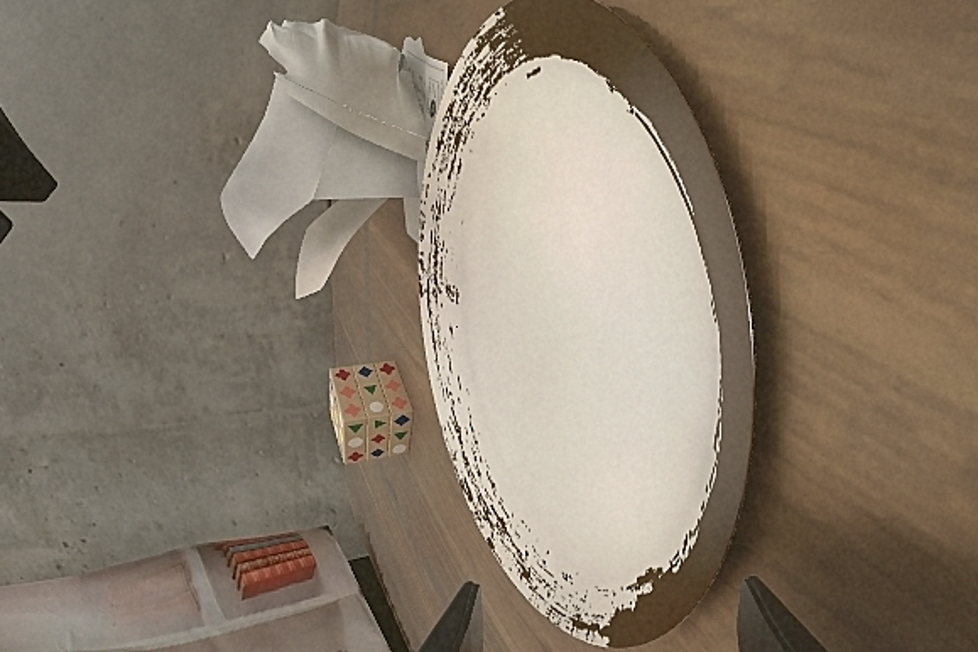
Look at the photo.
Q: Q: in the tool frame, how should the end effector translate to align with the crumpled white paper seen at (352, 137), in inches? No need to be exact. Don't use digits.
A: left five inches / up five inches
Q: Does the ray from the fingers go within 0.4 inches of the white plate seen at (566, 350)? Answer yes or no.
A: no
Q: If the gripper were to line up with the wooden cube seen at (375, 418), would it shift left or right?
A: left
Q: Euclidean distance, fingertips → the spot at (433, 419), in inches? No need to be exact. Don't use digits.
A: thirteen inches
Q: Robot, how far forward along the tool axis is the wooden cube seen at (375, 418) from your fingertips, in inches? No need to be exact. Don't use digits.
A: fourteen inches
